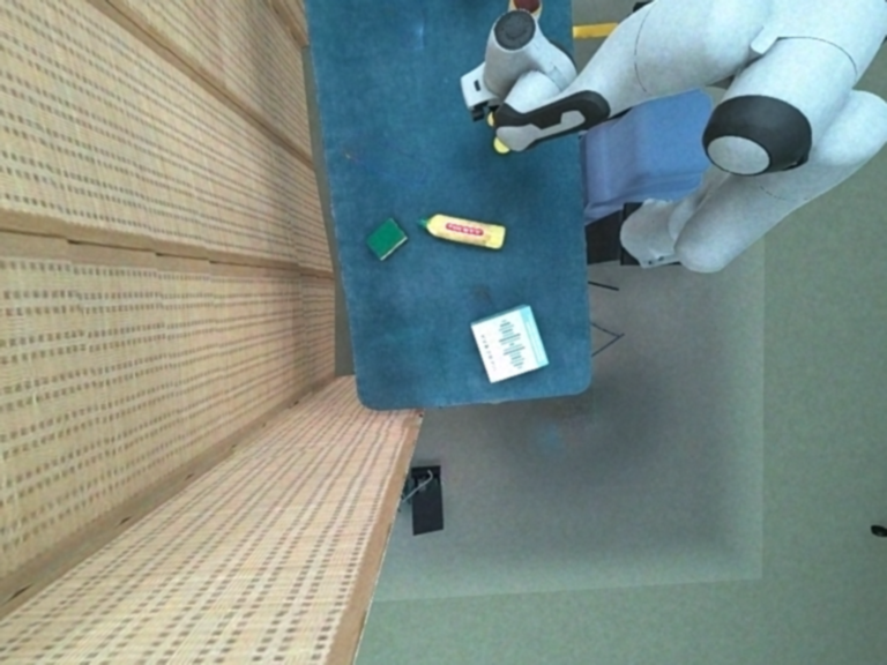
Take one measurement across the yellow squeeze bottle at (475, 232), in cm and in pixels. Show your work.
Actual size ≈ 21.1 cm
Opposite edges: (427, 223), (503, 238)
Size in pixels = √((503 − 427)² + (238 − 223)²) = 77 px
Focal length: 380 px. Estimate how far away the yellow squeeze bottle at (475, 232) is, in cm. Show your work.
Distance = focal length × actual size / size in pixels = 380 × 21.1 / 77 = 104.1 cm
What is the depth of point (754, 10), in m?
0.40
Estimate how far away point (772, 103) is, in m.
0.40
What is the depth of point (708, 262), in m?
0.70
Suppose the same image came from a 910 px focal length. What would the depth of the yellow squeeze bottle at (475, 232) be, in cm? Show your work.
Distance = focal length × actual size / size in pixels = 910 × 21.1 / 77 = 249.4 cm
